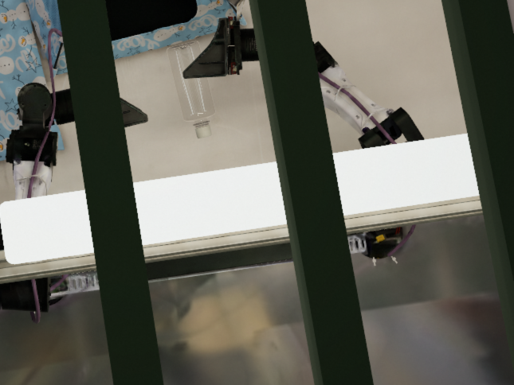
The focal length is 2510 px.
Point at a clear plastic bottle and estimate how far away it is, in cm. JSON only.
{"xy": [198, 99], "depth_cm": 433.4}
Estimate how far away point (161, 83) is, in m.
4.641
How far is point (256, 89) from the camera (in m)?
4.632
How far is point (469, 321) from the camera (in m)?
4.490
